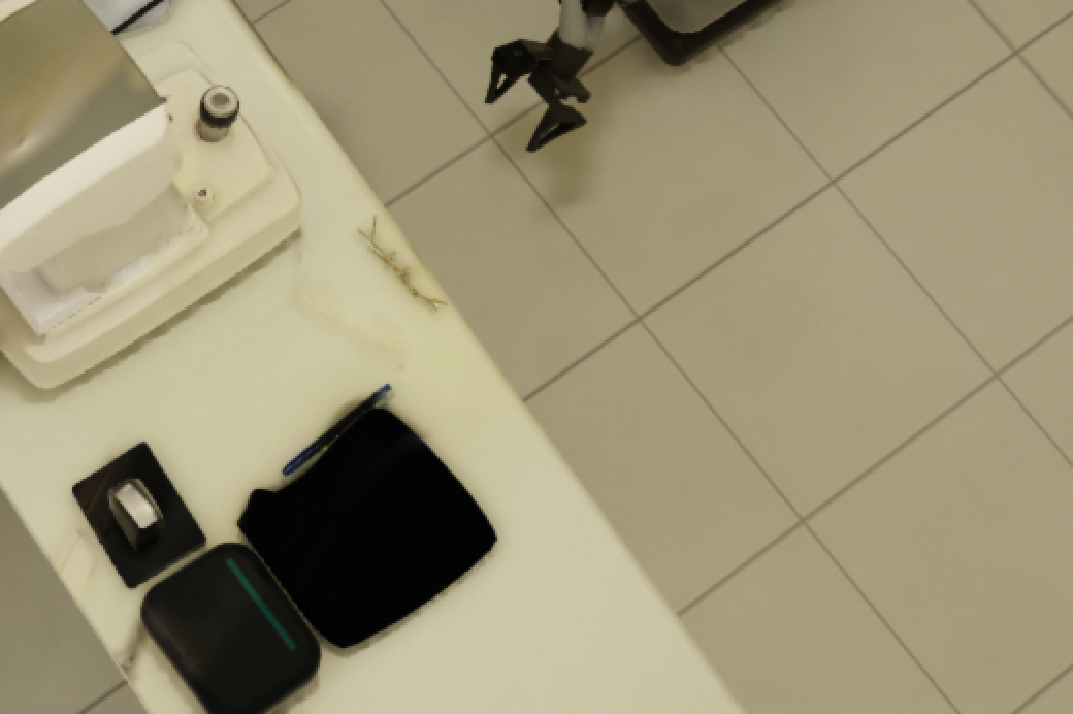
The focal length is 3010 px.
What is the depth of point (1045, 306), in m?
4.22
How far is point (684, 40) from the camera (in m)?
4.22
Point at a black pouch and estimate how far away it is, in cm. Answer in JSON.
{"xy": [347, 570], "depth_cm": 308.6}
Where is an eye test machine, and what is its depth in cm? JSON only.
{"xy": [139, 166], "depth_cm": 282.0}
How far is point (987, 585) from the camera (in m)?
4.04
